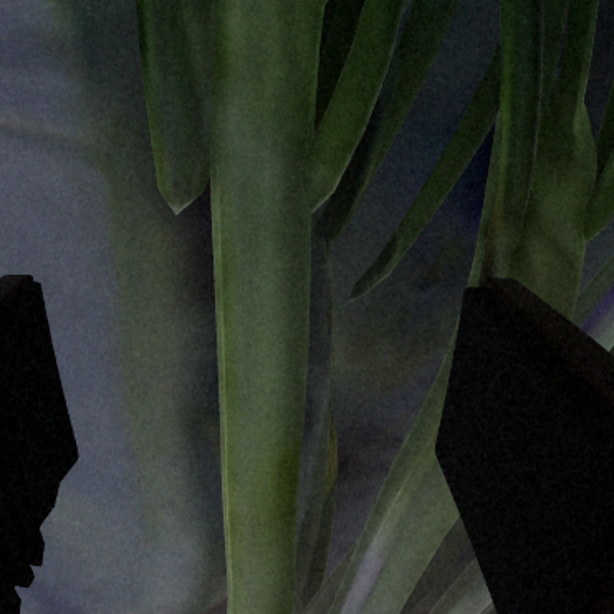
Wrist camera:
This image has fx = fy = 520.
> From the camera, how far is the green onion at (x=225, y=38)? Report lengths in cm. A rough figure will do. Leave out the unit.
11
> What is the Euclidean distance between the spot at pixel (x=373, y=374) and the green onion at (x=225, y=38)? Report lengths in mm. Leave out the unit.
129
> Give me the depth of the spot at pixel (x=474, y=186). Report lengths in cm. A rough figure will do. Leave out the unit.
17
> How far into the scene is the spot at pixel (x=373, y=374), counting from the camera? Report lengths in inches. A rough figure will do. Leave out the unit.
8
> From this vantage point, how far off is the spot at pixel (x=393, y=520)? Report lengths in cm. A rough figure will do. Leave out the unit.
15
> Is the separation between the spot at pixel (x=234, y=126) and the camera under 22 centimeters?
Yes
